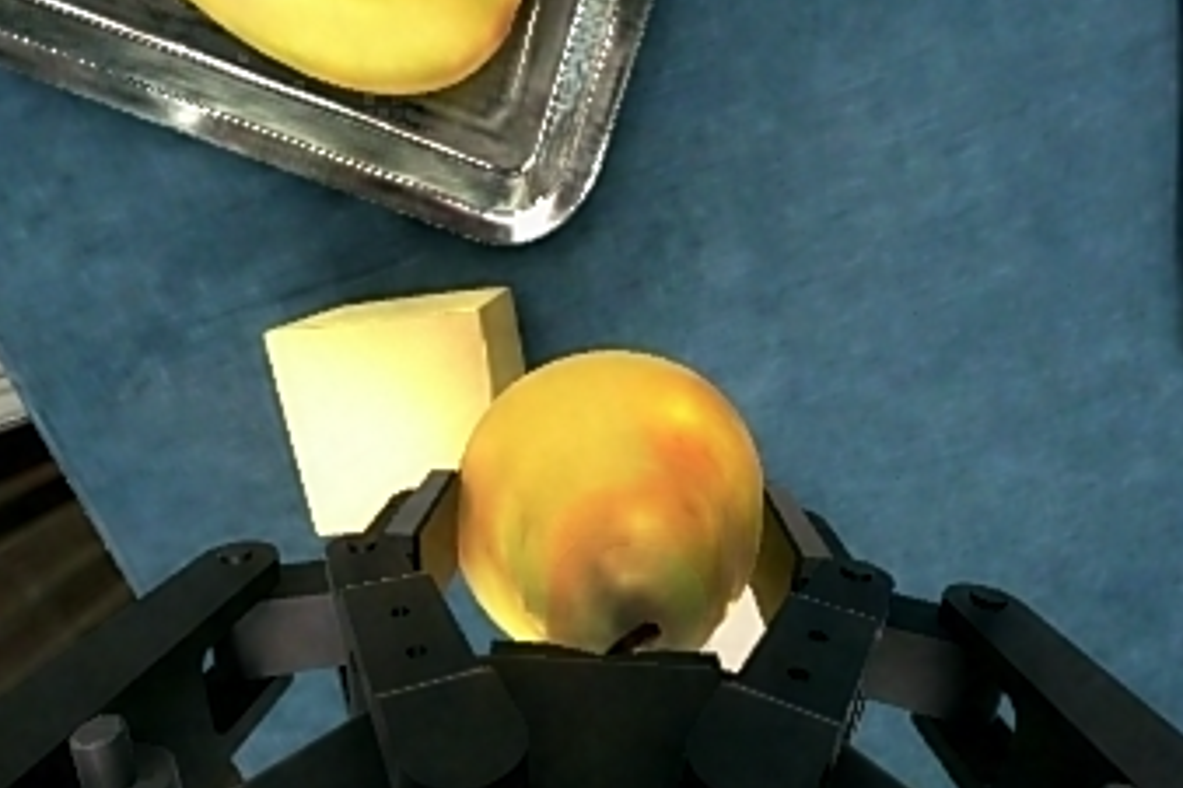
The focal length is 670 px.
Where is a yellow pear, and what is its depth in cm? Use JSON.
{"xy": [656, 541], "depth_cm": 10.2}
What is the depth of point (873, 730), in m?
0.33
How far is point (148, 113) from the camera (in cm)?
23.1
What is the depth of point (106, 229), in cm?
26.3
